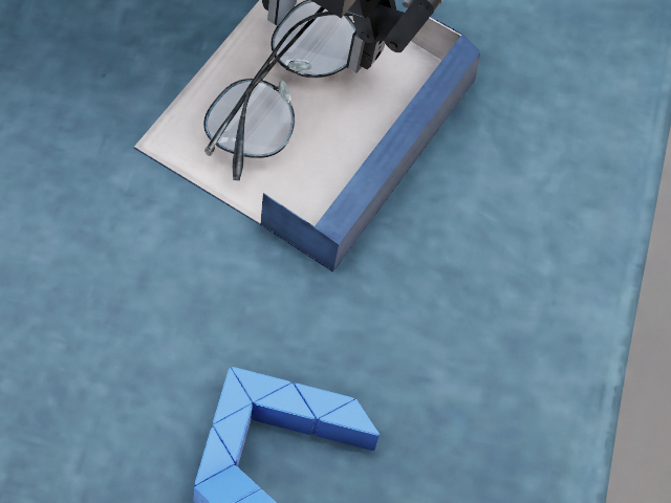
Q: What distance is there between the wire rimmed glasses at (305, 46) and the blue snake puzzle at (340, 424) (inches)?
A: 9.5 inches.
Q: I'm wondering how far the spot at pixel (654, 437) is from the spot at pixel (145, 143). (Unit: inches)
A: 35.9 inches.
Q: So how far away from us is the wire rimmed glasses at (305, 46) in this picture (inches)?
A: 36.5 inches.
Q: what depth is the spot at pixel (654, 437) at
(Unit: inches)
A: 65.1 inches.
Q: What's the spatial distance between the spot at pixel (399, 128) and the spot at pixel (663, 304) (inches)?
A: 35.9 inches.
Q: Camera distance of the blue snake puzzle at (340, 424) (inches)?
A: 31.9 inches.
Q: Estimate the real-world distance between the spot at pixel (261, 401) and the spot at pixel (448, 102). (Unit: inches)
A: 8.4 inches.
